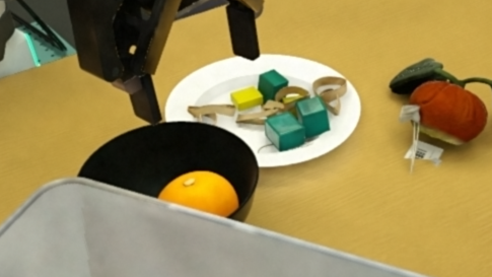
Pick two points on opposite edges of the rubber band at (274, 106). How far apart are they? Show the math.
True size ≈ 7.9 cm
Opposite edges: (245, 123), (304, 89)
Apparent size = √((304 - 245)² + (123 - 89)²) = 68 px
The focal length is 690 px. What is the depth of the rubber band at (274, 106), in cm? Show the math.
Distance from the camera = focal length × true size / apparent size = 690 × 7.9 / 68 = 80.2 cm
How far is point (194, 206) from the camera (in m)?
0.606
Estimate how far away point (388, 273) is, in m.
0.409
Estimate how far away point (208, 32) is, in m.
0.995
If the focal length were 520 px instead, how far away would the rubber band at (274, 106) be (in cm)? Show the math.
Distance from the camera = focal length × true size / apparent size = 520 × 7.9 / 68 = 60.4 cm
